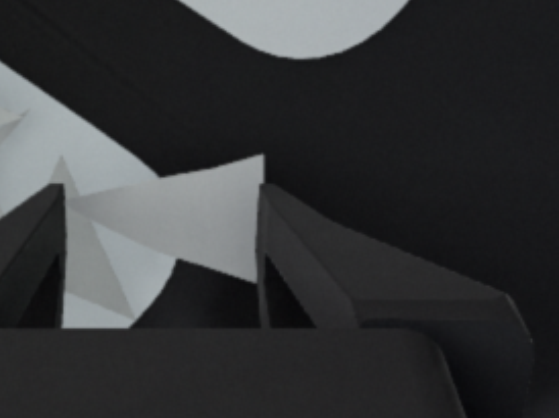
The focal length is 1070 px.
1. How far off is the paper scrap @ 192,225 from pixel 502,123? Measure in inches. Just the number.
2.6
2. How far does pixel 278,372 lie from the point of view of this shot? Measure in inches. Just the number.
4.6
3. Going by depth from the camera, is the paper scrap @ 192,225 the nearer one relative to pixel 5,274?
no
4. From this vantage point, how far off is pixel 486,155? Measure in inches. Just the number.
8.7
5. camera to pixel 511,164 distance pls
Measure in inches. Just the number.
8.7
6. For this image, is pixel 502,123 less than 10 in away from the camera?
yes
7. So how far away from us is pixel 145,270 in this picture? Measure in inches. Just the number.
9.5
